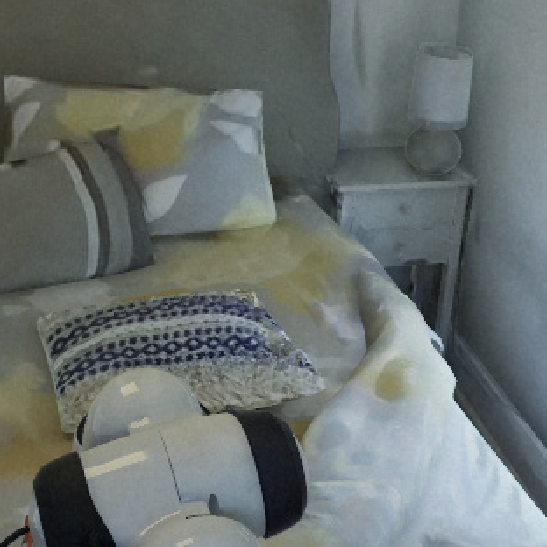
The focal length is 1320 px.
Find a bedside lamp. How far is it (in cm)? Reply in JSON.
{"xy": [451, 88], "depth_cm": 335.2}
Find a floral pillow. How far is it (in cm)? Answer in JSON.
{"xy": [190, 142], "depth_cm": 294.9}
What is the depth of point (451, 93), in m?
3.359
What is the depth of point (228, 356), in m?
2.343
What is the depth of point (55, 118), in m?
2.860
